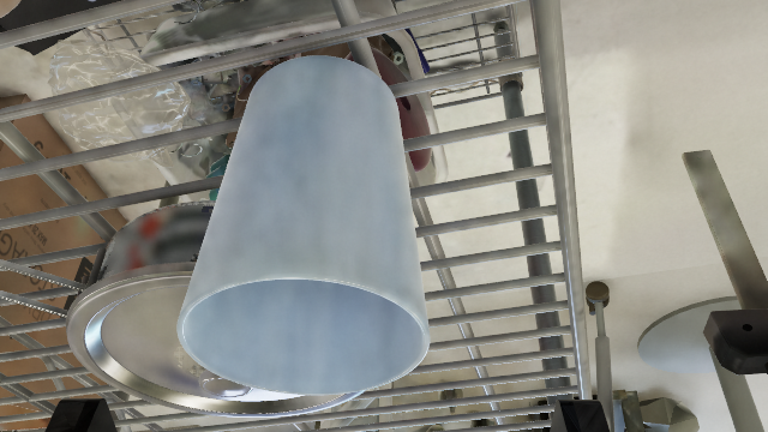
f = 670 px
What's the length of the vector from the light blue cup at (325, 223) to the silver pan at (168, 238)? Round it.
3 in
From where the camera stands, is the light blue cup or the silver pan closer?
The light blue cup
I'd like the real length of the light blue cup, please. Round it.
3 in
